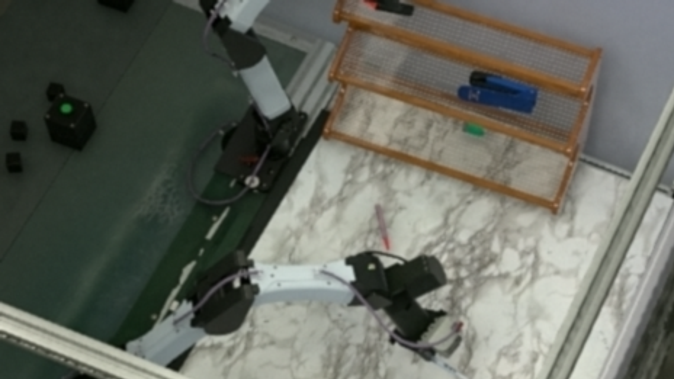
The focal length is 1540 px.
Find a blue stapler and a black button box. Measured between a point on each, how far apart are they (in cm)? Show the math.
Blue stapler: at (501, 89), depth ~ 289.7 cm
Black button box: at (77, 113), depth ~ 296.9 cm
Difference across the image ~ 81.8 cm
Depth difference = 296.9 - 289.7 = 7.2 cm
Total distance = sqrt(difference across the image**2 + depth difference**2) = sqrt(81.8**2 + 7.2**2) = 82.1 cm
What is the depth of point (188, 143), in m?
3.043
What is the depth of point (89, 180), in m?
2.994
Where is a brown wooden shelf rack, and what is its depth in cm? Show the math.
Pixel: (395, 58)
Edge pixels: (332, 62), (586, 134)
Span in pixels = sqrt((586 - 332)**2 + (134 - 62)**2) = 264 px
True span ~ 50.7 cm
Depth = focal length * true span / span in pixels = 1540 * 50.7 / 264 = 295.8 cm
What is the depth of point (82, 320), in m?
2.847
